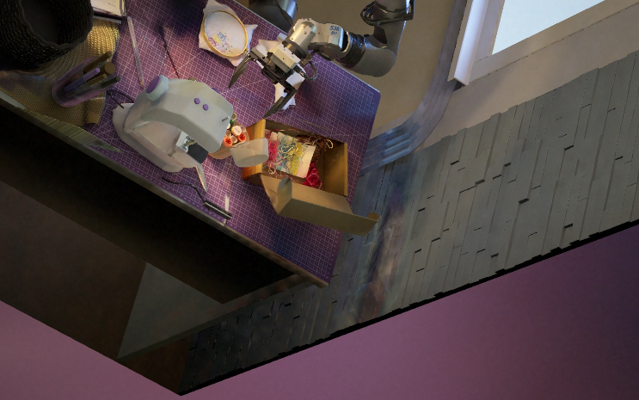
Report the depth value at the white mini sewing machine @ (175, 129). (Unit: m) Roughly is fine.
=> 4.5
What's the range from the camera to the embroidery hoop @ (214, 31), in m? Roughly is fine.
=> 4.6
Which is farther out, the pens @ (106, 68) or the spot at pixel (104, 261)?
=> spot at pixel (104, 261)
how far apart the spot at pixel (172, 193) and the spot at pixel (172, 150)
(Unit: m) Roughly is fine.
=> 0.1
